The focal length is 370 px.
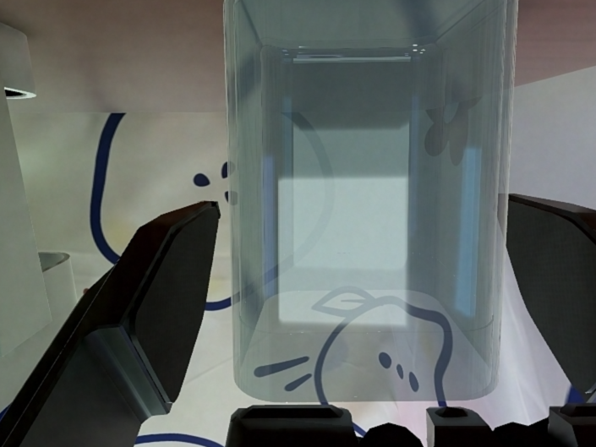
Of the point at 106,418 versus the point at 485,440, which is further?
the point at 106,418

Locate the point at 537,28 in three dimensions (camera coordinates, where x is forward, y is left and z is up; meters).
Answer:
(0.120, -0.081, 0.066)

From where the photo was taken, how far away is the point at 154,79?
0.212 m

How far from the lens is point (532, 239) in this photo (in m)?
0.084

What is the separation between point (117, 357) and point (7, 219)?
7.8cm

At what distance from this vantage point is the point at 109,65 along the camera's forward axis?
0.176 meters

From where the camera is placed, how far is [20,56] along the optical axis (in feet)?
0.410

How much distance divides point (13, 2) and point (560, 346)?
15.8cm

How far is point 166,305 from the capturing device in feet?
0.237

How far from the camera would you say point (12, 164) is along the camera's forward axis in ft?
0.381

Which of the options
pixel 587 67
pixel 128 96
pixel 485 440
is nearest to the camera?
pixel 485 440

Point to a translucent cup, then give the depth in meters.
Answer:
(319, 312), 0.086 meters

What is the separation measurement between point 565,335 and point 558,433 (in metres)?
0.058

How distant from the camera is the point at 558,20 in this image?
0.112m

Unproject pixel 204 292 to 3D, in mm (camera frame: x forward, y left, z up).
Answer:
(94, 23, -18)

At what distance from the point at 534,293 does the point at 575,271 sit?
15mm

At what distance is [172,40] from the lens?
0.137m
